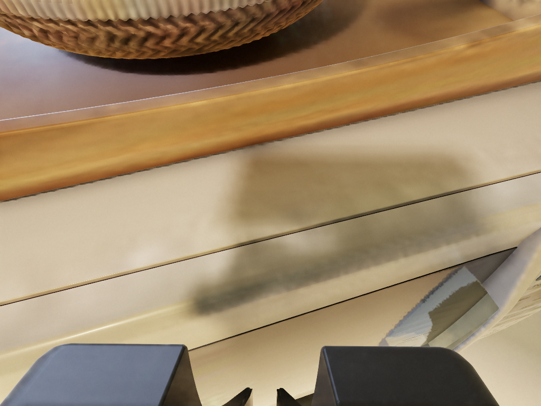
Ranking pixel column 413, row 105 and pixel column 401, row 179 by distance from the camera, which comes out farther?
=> pixel column 413, row 105
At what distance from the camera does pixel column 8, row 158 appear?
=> 12.1 centimeters
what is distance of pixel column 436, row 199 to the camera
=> 15.0 centimeters
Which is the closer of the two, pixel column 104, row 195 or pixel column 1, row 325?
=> pixel column 1, row 325
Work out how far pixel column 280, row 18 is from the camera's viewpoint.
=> 16.6 centimeters
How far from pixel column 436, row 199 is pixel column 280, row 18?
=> 11.2 centimeters
